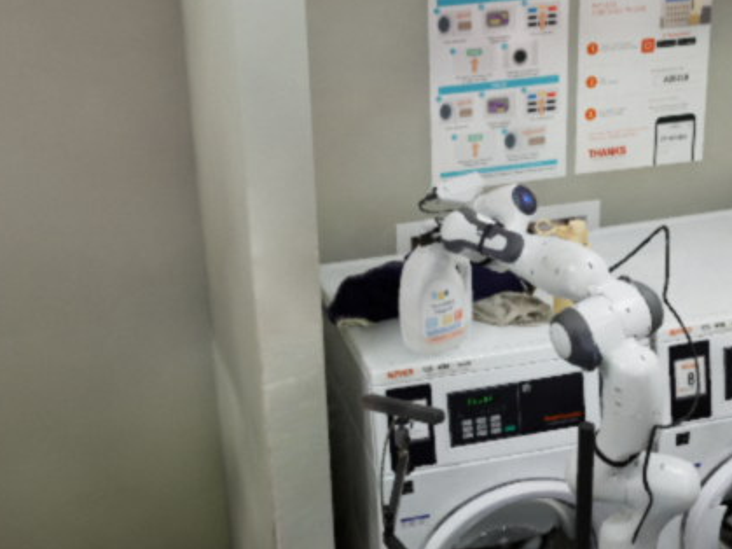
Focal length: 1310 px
The depth of the white detergent bottle at (435,310) is 2.99 m.
The grey beige cloth at (531,310) sits 3.16 m from the camera.
The camera is separated from pixel (172,249) by 3.56 m.
The white detergent bottle at (435,310) and the grey beige cloth at (531,310) are 0.30 m apart.
From where the picture was taken, pixel (119,516) is about 3.83 m away.
Seen from the camera, pixel (727,130) lies at a depth of 3.86 m.
From where the picture was taken, pixel (11,369) is about 3.57 m away.
